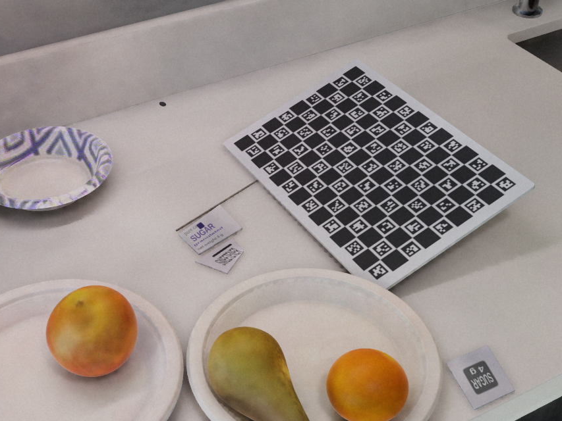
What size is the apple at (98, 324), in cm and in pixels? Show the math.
Actual size ≈ 7.7 cm
Endpoints: (59, 364), (125, 298)
Size in pixels = √((125 − 59)² + (364 − 298)²) = 93 px
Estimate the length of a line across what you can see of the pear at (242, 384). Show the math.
Actual size ≈ 6.2 cm
Endpoints: (217, 395), (287, 367)
Size in pixels = √((287 − 217)² + (395 − 367)²) = 75 px
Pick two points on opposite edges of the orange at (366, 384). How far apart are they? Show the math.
Actual size ≈ 6.6 cm
Endpoints: (326, 384), (408, 384)
Size in pixels = 408 − 326 = 82 px
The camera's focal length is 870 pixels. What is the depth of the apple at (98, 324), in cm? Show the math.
Depth = focal length × actual size / size in pixels = 870 × 7.7 / 93 = 72.0 cm
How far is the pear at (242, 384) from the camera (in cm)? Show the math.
Depth = focal length × actual size / size in pixels = 870 × 6.2 / 75 = 71.9 cm
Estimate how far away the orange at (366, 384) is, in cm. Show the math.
Depth = focal length × actual size / size in pixels = 870 × 6.6 / 82 = 70.0 cm
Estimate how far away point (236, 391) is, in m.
0.696
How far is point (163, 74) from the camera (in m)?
1.098
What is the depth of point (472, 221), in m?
0.851
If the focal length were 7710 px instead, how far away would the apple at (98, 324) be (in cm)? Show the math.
Depth = focal length × actual size / size in pixels = 7710 × 7.7 / 93 = 638.4 cm
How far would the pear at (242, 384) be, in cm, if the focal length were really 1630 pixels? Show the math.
Depth = focal length × actual size / size in pixels = 1630 × 6.2 / 75 = 134.7 cm
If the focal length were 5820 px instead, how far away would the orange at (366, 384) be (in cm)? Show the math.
Depth = focal length × actual size / size in pixels = 5820 × 6.6 / 82 = 468.4 cm
